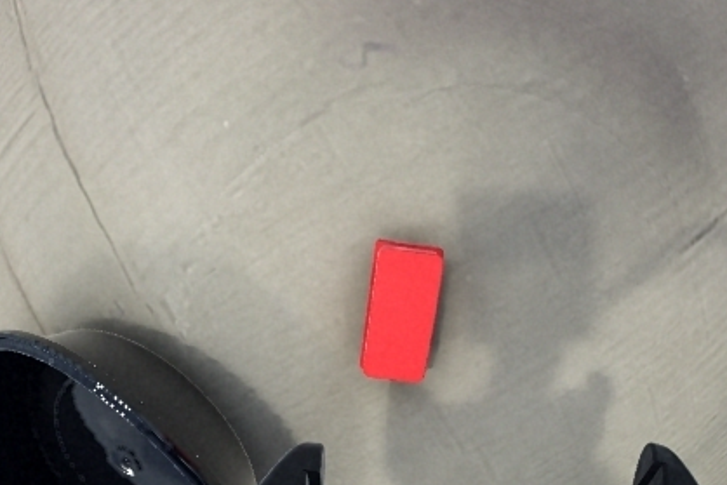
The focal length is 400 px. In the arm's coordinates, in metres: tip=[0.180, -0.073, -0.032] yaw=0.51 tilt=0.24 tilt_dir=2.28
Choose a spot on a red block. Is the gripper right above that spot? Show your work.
Red block: at (406, 346)
Spot straight below the gripper: (400, 359)
Error right in the picture ≈ 0.002 m
Error up in the picture ≈ 0.003 m
Picture right, in the arm's axes = (cos(yaw), sin(yaw)) = (cos(0.51), sin(0.51)) = (0.873, 0.488)
Picture up, in the arm's axes = (-sin(yaw), cos(yaw)) = (-0.488, 0.873)
Move = error right * picture right + error up * picture up = 0.002 * (0.873, 0.488) + 0.003 * (-0.488, 0.873) = (0.000, 0.004) m
Target = tip + move = (0.180, -0.073) + (0.000, 0.004) = (0.180, -0.069) m
Length of the move = sqrt(0.000^2 + 0.004^2) = 0.004 m
Lined up (within 0.02 m)? 0.004 < 0.02, so yes
